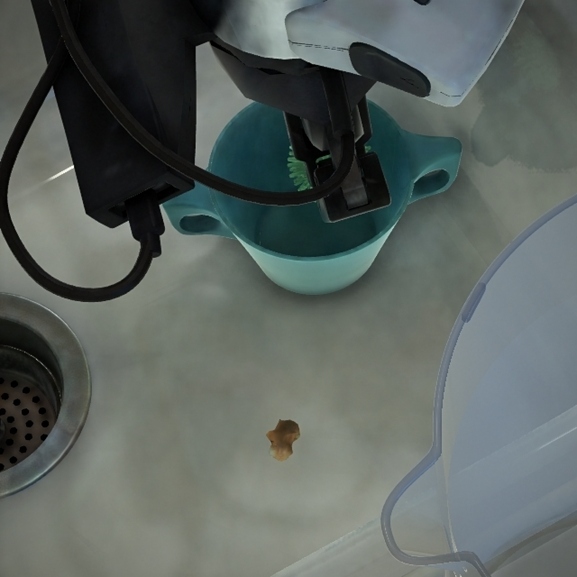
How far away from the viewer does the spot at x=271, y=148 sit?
approximately 86.0 cm
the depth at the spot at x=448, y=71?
approximately 60.7 cm
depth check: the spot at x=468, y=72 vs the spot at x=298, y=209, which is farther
the spot at x=298, y=209
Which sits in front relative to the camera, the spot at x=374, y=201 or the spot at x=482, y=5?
the spot at x=482, y=5
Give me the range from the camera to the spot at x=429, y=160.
approximately 81.5 cm
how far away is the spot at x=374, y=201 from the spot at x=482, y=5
approximately 12.1 cm
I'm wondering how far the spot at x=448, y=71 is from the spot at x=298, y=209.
approximately 27.9 cm
